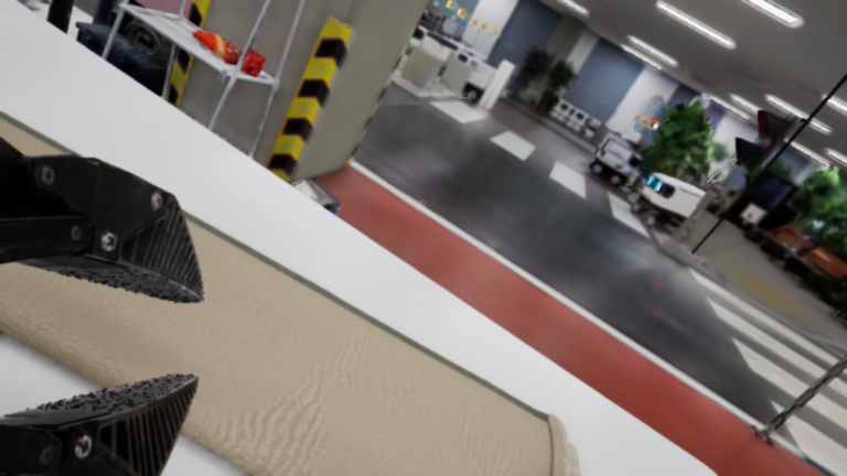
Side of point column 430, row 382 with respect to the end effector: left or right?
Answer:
Right.
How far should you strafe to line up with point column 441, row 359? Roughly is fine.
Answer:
Right 0.10 metres.
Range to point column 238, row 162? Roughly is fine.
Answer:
0.52 metres.
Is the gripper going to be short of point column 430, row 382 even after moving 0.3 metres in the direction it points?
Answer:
No.
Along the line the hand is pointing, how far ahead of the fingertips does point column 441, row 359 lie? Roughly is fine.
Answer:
0.22 metres.
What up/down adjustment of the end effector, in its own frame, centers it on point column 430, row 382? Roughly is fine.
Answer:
Down 0.03 metres.
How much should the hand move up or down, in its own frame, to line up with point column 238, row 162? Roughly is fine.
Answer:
Up 0.18 metres.
